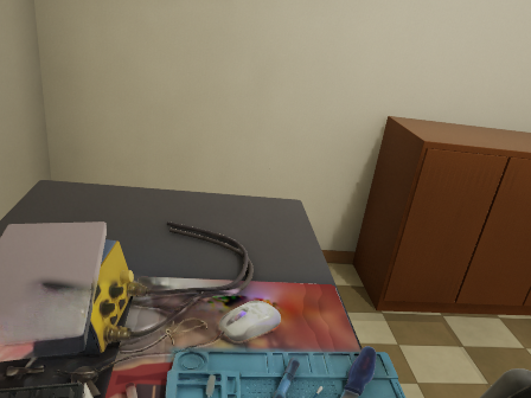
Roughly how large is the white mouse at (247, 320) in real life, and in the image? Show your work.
Physical size ≈ 8.9 cm
Edges: (221, 330), (276, 309)
Size in the image = sqrt((276 - 221)^2 + (330 - 309)^2) = 59 px
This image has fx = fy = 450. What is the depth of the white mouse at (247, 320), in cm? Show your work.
Distance = focal length * physical size / size in the image = 450 * 8.9 / 59 = 67.9 cm
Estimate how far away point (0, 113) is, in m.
1.485
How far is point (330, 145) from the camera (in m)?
2.123
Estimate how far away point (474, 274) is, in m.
2.030
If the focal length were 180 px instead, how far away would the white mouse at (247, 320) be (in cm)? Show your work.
Distance = focal length * physical size / size in the image = 180 * 8.9 / 59 = 27.2 cm
